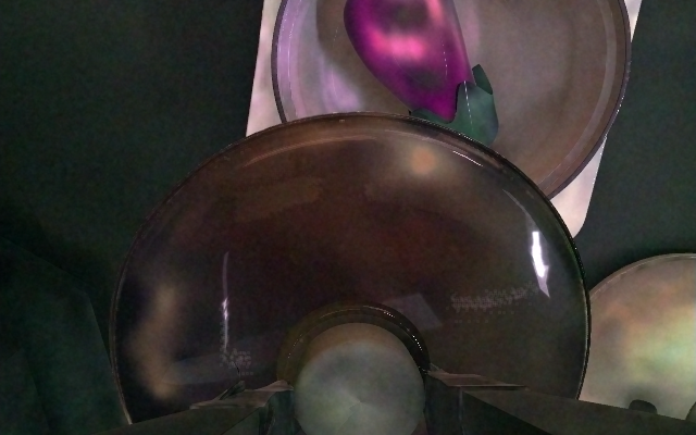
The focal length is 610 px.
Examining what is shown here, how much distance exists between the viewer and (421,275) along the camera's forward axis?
135mm

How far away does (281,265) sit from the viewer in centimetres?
13.4

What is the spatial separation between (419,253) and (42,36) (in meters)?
0.239

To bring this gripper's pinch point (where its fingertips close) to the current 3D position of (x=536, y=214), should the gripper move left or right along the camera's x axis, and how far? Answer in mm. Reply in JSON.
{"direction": "right", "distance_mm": 40}

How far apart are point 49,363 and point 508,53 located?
0.832 feet

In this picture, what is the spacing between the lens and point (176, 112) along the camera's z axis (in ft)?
0.967

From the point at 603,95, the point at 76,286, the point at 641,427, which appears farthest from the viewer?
the point at 76,286

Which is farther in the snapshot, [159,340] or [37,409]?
[37,409]

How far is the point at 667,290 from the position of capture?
10.87 inches

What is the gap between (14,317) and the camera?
29.0cm

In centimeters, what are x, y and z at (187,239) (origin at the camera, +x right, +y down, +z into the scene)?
(-3.5, 0.5, 13.4)

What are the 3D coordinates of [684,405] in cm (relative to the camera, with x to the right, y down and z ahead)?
(14.0, 7.8, 25.5)

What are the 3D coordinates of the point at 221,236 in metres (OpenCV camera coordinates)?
(-0.027, 0.004, 0.133)

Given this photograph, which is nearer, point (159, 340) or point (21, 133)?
point (159, 340)

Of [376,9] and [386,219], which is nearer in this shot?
[386,219]

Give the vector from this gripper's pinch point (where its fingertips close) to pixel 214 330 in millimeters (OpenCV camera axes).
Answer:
(-32, -11, 5)

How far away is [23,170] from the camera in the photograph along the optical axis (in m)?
0.300

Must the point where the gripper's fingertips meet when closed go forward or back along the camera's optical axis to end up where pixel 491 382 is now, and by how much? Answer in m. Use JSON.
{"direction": "back", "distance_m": 0.021}

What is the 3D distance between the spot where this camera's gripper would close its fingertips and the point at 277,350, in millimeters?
20

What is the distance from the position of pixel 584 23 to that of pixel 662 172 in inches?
4.63

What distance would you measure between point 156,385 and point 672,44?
274 millimetres

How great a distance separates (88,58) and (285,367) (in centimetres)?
21.7

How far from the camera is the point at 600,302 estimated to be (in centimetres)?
29.7

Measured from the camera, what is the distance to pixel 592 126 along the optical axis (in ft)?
0.695

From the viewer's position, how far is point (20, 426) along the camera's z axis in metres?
0.280

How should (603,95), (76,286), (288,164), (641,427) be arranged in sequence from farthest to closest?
(76,286) → (603,95) → (288,164) → (641,427)

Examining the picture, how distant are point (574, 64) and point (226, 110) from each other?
6.17 inches
